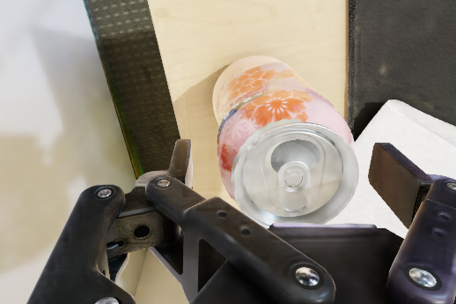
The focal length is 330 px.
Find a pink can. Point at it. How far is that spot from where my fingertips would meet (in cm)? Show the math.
Where the fingertips would meet: at (277, 146), depth ≈ 17.1 cm
Pink can: at (262, 103), depth ≈ 14.5 cm
Forward = object depth − fingertip depth = 14.5 − 17.1 = -2.6 cm
Right of the fingertips ≈ -1.1 cm
Down from the fingertips ≈ -2.2 cm
Straight-line distance = √(forward² + right² + down²) = √((-2.6)² + (-1.1)² + (-2.2)²) = 3.6 cm
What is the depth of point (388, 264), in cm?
8.1
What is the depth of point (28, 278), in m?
0.533
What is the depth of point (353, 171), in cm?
14.1
